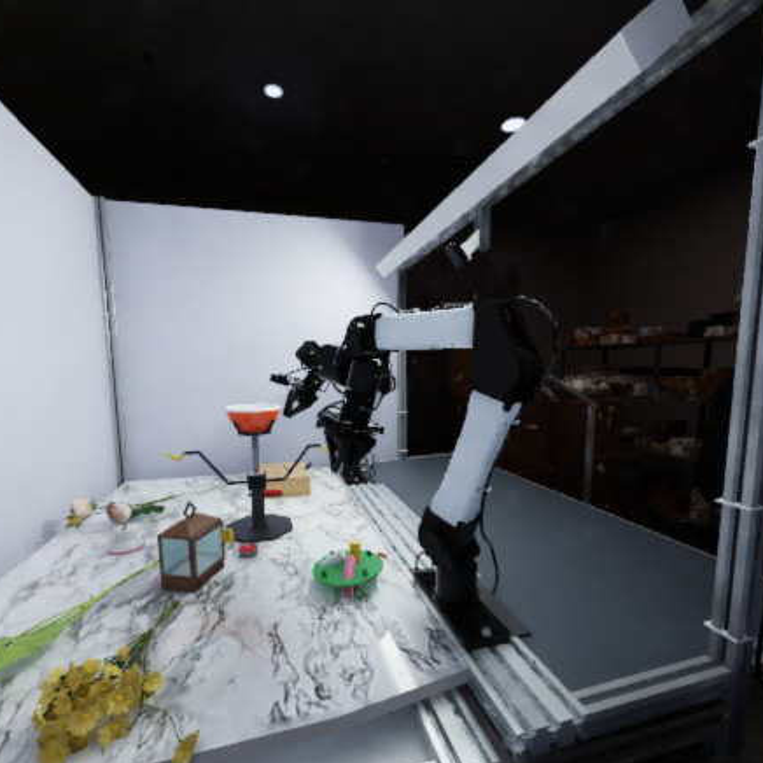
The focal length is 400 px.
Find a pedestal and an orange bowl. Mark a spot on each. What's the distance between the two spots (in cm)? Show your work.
Pedestal: pixel (245, 529), depth: about 90.1 cm
Orange bowl: pixel (258, 420), depth: about 83.7 cm
Difference in the image plane: about 25.2 cm
Depth difference = 90.1 - 83.7 = 6.4 cm
Total distance = sqrt(difference in the image plane^2 + depth difference^2) = sqrt(25.2^2 + 6.4^2) = 26.0 cm
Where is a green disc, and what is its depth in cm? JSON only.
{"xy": [361, 569], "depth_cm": 67.0}
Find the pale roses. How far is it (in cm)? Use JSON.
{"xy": [123, 511], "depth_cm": 93.1}
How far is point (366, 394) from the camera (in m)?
0.69
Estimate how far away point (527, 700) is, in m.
0.44
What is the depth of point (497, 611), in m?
0.60
